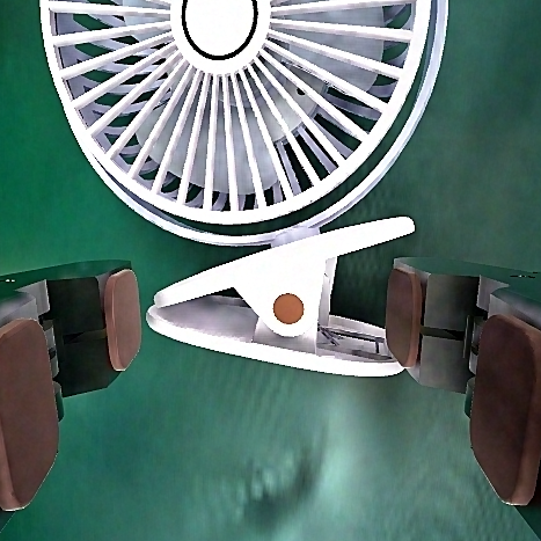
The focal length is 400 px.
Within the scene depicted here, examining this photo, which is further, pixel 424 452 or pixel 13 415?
pixel 424 452

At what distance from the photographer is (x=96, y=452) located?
0.766ft

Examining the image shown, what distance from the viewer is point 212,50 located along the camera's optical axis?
0.148m

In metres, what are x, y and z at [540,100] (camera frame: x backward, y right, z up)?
(-0.190, 0.120, 0.074)

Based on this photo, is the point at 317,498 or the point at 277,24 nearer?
the point at 277,24

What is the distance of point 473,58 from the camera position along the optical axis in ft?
0.642

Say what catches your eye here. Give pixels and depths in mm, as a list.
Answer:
- white fan (284, 297): 141 mm

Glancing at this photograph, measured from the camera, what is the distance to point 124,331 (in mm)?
123

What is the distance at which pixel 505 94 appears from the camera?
0.633 ft

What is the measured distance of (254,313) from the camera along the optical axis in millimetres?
199

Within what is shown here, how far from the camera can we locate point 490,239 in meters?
0.193

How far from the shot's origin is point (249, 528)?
215 mm

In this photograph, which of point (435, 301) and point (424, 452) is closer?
point (435, 301)

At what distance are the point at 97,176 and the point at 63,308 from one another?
0.148m

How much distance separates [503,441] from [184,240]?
185mm

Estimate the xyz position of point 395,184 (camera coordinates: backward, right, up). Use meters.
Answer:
(-0.202, 0.060, 0.040)

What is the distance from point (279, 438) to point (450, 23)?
21.9 cm

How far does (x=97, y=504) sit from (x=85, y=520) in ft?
0.051
